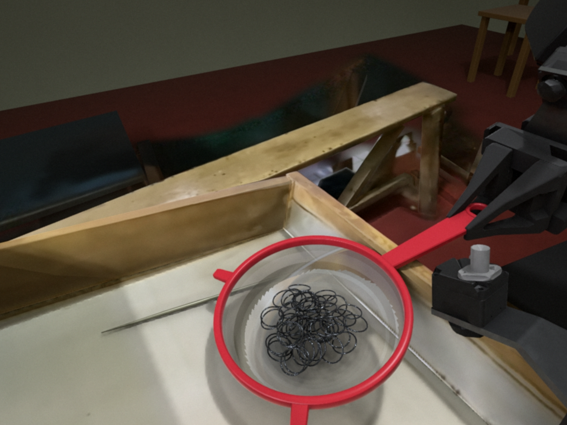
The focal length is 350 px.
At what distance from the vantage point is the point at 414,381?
0.259 metres

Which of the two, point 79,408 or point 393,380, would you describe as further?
point 393,380

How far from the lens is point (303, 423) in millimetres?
185

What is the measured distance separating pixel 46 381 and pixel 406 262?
0.258 meters

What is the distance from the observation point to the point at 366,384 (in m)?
0.195

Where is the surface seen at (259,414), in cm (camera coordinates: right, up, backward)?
(-1.5, -13.0, -22.7)

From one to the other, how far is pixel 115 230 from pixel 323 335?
174 millimetres

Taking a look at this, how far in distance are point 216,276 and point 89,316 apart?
101mm

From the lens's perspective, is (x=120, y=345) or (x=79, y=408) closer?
(x=79, y=408)

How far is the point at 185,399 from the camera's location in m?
0.229

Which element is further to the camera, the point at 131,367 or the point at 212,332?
the point at 212,332

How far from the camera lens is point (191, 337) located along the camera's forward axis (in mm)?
267

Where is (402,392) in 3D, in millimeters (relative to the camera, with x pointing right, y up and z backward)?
(85, -129, -251)

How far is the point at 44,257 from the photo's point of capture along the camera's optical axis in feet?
0.809

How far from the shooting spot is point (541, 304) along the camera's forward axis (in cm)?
70.3

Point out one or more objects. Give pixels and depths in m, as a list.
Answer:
- thin grey metal rod (184, 307): 0.285 m

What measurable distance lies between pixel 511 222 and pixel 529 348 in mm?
186

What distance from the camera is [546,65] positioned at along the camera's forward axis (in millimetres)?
247
